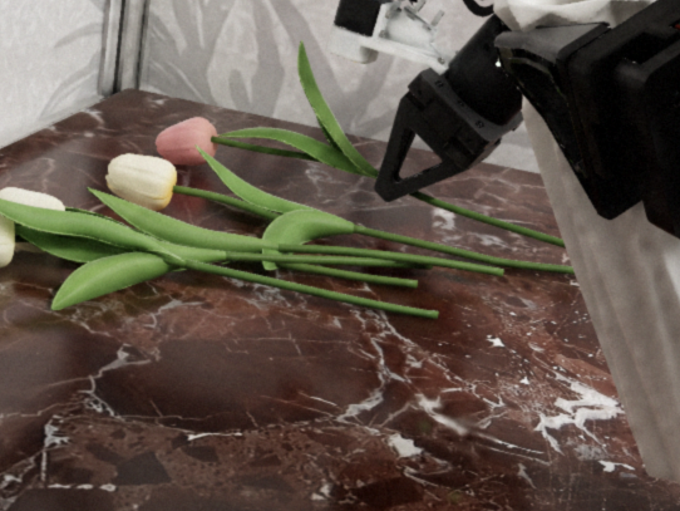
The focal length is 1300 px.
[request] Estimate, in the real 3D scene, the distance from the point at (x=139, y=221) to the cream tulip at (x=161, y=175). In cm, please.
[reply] 8.5cm
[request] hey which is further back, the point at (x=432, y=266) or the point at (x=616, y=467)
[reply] the point at (x=432, y=266)
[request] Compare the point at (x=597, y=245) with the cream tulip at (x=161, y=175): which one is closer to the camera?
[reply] the point at (x=597, y=245)
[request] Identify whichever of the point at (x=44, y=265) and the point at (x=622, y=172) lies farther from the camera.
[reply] the point at (x=44, y=265)
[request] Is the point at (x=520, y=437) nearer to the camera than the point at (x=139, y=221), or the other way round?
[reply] the point at (x=520, y=437)
